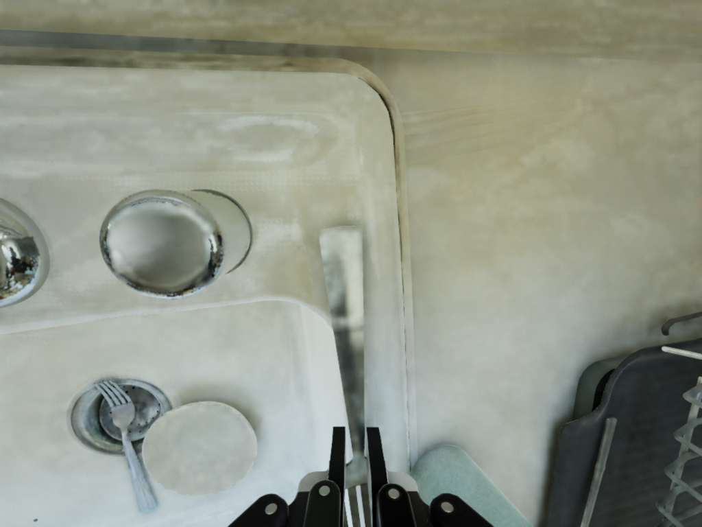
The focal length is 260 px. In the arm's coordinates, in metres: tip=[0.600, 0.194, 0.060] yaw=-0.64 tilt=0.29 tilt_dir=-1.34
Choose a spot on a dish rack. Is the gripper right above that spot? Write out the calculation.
Dish rack: at (670, 519)
Where the gripper would land: (339, 383)
Gap right in the image ≈ 0.221 m
Gap up in the image ≈ -0.086 m
Image right, in the arm's axes = (cos(yaw), sin(yaw)) = (cos(-0.64), sin(-0.64)) = (0.802, -0.597)
Image up, in the arm's axes = (-sin(yaw), cos(yaw)) = (0.597, 0.802)
Move = gap right × image right + gap up × image up = 0.221 × (0.802, -0.597) + (-0.086) × (0.597, 0.802) = (0.126, -0.201) m
New position = tip + move = (0.600, 0.194) + (0.126, -0.201) = (0.726, -0.007) m
Distance to move = √(0.126² + (-0.201)²) = 0.237 m
Lined up (within 0.02 m)? 0.237 ≥ 0.02, so no
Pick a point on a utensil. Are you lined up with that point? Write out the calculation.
Utensil: at (123, 416)
Where the gripper would land: (339, 383)
Gap right in the image ≈ -0.261 m
Gap up in the image ≈ -0.142 m
Image right, in the arm's axes = (cos(yaw), sin(yaw)) = (cos(-0.64), sin(-0.64)) = (0.802, -0.597)
Image up, in the arm's axes = (-sin(yaw), cos(yaw)) = (0.597, 0.802)
Move = gap right × image right + gap up × image up = -0.261 × (0.802, -0.597) + (-0.142) × (0.597, 0.802) = (-0.294, 0.042) m
New position = tip + move = (0.600, 0.194) + (-0.294, 0.042) = (0.306, 0.236) m
Distance to move = √((-0.294)² + 0.042²) = 0.297 m
Lined up (within 0.02 m)? 0.297 ≥ 0.02, so no
